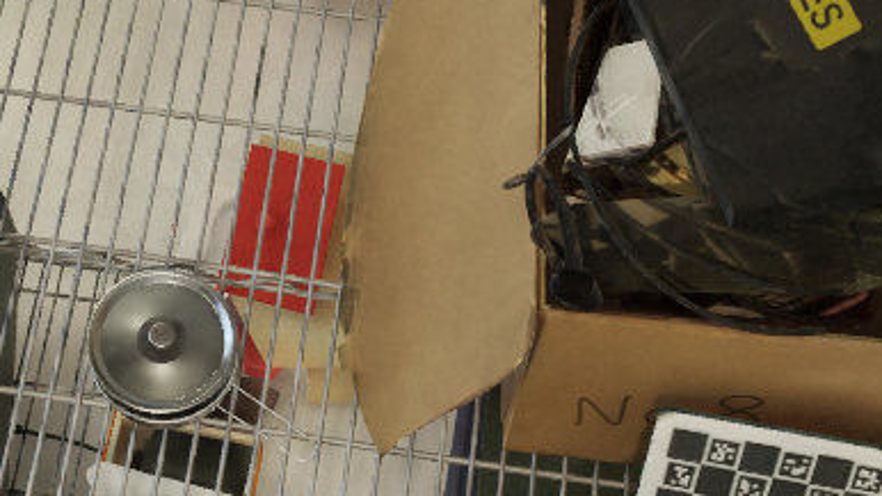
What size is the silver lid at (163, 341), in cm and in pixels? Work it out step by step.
Actual size: about 9.8 cm
Edge pixels: (86, 341), (237, 341)
Size in pixels = 237 - 86 = 151 px
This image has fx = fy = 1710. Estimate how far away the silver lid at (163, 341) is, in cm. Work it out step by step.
Distance = focal length * actual size / size in pixels = 1710 * 9.8 / 151 = 111.0 cm
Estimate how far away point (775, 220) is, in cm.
91.0
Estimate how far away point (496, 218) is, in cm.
101.6
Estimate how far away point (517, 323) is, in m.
0.956
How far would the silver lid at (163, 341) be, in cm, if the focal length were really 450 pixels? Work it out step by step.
Distance = focal length * actual size / size in pixels = 450 * 9.8 / 151 = 29.2 cm
